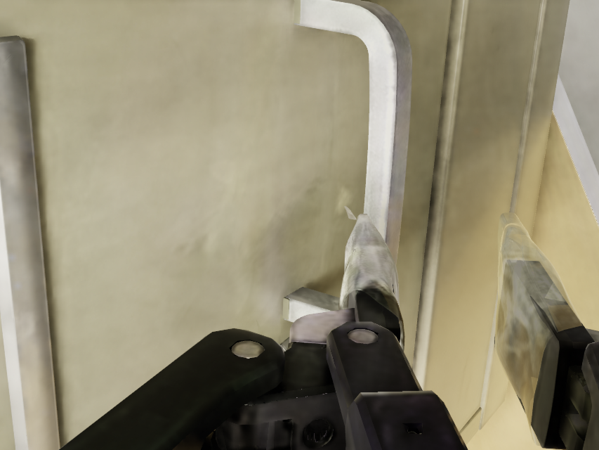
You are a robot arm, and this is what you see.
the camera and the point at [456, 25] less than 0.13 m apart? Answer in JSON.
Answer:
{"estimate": false}
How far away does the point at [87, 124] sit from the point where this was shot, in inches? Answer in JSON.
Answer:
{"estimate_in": 6.0}
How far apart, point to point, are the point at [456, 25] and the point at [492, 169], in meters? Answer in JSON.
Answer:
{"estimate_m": 0.083}
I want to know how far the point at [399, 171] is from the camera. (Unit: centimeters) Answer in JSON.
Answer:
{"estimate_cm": 20.0}
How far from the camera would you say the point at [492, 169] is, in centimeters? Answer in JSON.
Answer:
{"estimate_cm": 34.3}
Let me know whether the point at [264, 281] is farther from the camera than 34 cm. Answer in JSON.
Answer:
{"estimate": false}
